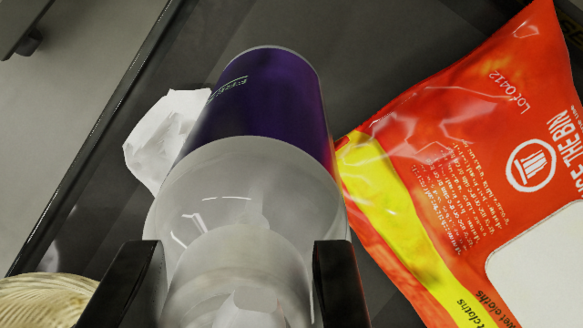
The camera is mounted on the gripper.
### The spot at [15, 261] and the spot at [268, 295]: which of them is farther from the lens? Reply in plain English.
Between the spot at [15, 261] and the spot at [268, 295], the greater distance from the camera belongs to the spot at [15, 261].

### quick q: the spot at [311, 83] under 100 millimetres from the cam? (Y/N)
N

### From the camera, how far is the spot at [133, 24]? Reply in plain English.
The range from the camera to the spot at [133, 24] is 1110 millimetres.

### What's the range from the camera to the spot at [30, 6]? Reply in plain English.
Seen from the camera, the spot at [30, 6] lies at a depth of 1005 millimetres.

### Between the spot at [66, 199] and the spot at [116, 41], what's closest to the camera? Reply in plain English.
Looking at the spot at [66, 199] and the spot at [116, 41], the camera sits closer to the spot at [66, 199].

